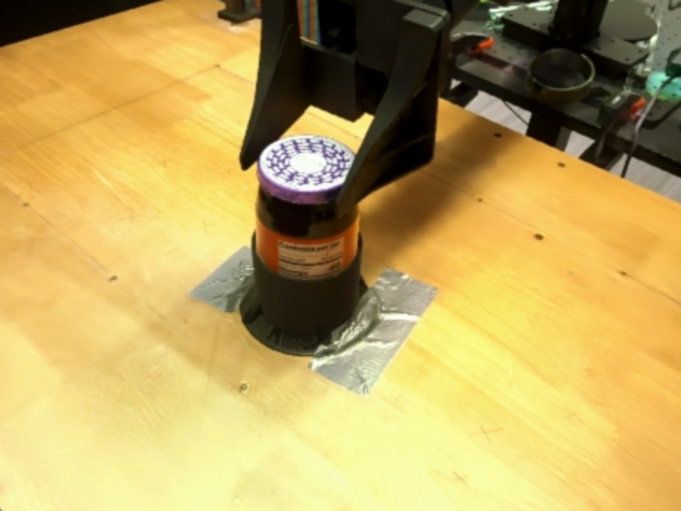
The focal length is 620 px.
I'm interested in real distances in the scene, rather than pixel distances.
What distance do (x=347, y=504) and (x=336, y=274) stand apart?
5.68 inches

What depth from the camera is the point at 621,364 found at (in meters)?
0.461

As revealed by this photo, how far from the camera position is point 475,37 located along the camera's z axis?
0.846m

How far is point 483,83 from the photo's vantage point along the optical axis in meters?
0.833

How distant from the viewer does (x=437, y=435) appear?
1.349 ft

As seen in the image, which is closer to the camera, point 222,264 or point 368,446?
point 368,446

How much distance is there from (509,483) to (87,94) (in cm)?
60.6

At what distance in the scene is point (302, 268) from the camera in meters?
0.414

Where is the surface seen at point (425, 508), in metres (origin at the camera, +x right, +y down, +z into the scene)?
(0.051, 0.152, 0.374)

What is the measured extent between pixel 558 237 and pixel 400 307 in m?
0.178

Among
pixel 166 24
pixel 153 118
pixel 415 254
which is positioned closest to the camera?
pixel 415 254

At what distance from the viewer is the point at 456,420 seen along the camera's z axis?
1.378 feet

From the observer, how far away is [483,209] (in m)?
0.592

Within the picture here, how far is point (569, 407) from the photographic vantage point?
17.00 inches

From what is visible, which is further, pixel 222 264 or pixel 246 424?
pixel 222 264

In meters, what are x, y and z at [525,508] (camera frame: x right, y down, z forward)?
(0.112, 0.153, 0.377)

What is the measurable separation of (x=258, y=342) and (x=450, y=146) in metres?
0.332
